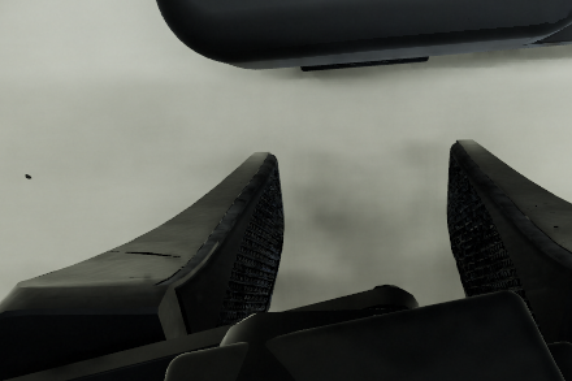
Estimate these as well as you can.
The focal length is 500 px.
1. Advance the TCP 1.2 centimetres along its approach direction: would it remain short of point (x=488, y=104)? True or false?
true
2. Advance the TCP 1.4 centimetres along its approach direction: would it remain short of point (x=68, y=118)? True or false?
true
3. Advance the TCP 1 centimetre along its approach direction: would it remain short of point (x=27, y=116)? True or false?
true
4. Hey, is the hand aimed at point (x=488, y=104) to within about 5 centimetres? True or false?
true
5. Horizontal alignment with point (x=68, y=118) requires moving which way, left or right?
Left!
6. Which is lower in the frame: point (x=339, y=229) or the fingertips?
In the frame, point (x=339, y=229) appears lower than the fingertips.
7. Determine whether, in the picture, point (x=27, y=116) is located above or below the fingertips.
Point (x=27, y=116) appears above the fingertips in the picture.
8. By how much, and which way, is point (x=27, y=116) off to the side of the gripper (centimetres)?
Around 9.8 centimetres left.
